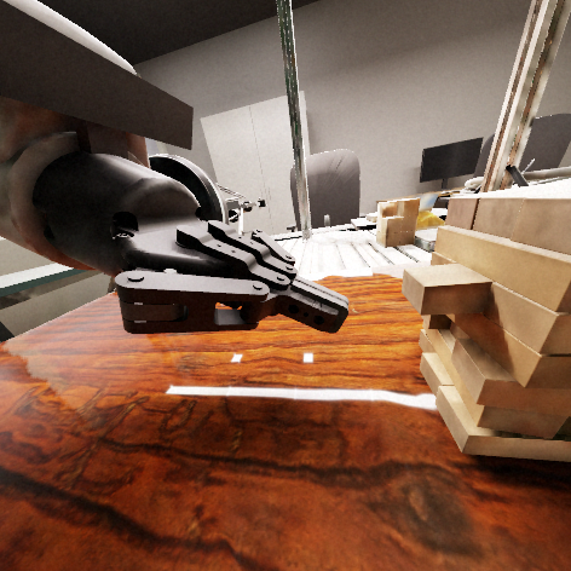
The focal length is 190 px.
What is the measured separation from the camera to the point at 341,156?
46.30 inches

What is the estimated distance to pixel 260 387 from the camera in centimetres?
13.4

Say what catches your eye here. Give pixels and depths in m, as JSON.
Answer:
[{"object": "protruding wooden block", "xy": [438, 289], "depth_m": 0.077}]

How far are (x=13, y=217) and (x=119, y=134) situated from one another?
0.226ft

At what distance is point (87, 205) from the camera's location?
0.326 ft

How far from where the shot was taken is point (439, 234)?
109mm

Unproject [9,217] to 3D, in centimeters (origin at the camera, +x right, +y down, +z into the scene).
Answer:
(-13.6, -3.3, 10.3)

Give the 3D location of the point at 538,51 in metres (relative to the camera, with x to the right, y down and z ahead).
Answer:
(0.352, -0.321, 0.256)

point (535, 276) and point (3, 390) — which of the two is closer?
point (535, 276)

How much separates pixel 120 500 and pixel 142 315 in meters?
0.094

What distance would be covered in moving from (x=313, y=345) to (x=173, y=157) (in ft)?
1.651

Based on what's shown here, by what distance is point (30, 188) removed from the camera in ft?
0.343

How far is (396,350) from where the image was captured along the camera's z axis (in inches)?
5.60

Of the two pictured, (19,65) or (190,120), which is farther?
(190,120)

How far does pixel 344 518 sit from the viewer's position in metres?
0.070

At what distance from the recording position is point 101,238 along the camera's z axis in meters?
0.100

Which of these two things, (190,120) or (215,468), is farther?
(190,120)

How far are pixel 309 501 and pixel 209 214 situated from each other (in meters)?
0.488
